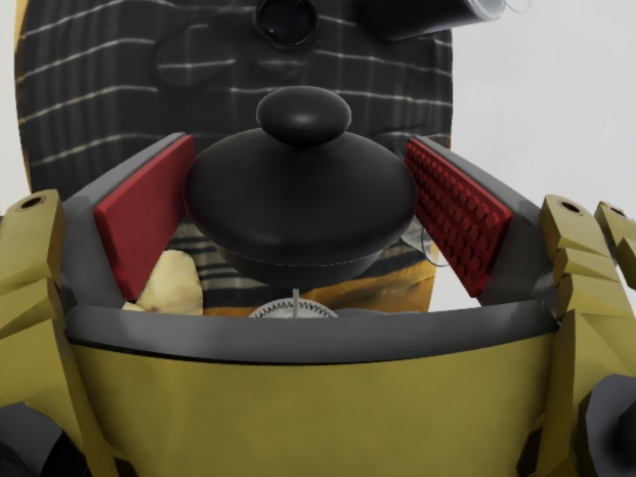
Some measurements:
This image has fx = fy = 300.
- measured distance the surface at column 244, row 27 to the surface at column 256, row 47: 2.3 centimetres
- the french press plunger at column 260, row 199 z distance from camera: 7.0 centimetres
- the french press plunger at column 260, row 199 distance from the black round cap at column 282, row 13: 25.8 centimetres
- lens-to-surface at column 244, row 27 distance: 22.2 centimetres
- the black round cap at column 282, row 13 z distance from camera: 23.0 centimetres
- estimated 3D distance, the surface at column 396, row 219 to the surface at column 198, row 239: 24.9 centimetres
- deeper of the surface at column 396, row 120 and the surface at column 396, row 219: the surface at column 396, row 120
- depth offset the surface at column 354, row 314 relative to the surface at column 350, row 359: 31.9 centimetres
